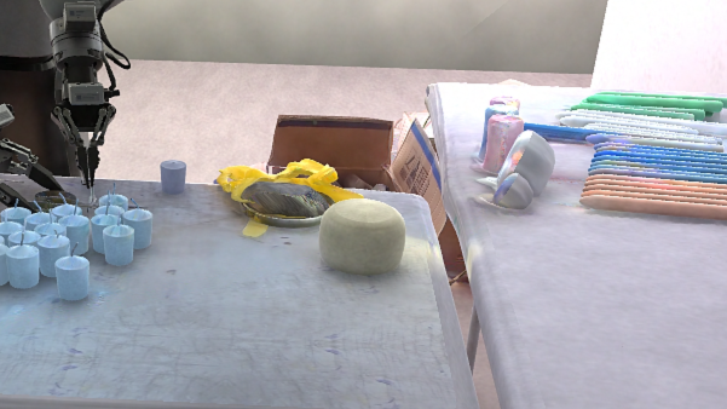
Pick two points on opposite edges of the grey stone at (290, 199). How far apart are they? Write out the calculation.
True span ~ 12.3 cm
Opposite edges: (240, 196), (327, 202)
Span in the image = sqrt((327 - 240)**2 + (202 - 196)**2) = 87 px
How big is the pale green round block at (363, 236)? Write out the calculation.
True span ~ 10.6 cm
Opposite edges: (319, 233), (405, 240)
Span in the image = sqrt((405 - 319)**2 + (240 - 233)**2) = 86 px
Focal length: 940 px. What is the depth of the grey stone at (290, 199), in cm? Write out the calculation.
Distance from the camera = focal length * true span / span in the image = 940 * 12.3 / 87 = 132.9 cm
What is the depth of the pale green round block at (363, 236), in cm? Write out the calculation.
Distance from the camera = focal length * true span / span in the image = 940 * 10.6 / 86 = 115.9 cm
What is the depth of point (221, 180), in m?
1.403
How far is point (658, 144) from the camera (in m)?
1.579
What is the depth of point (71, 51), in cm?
135.4
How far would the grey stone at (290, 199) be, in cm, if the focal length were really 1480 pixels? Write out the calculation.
Distance from the camera = focal length * true span / span in the image = 1480 * 12.3 / 87 = 209.2 cm
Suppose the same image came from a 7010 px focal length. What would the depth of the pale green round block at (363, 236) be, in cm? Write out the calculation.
Distance from the camera = focal length * true span / span in the image = 7010 * 10.6 / 86 = 864.0 cm
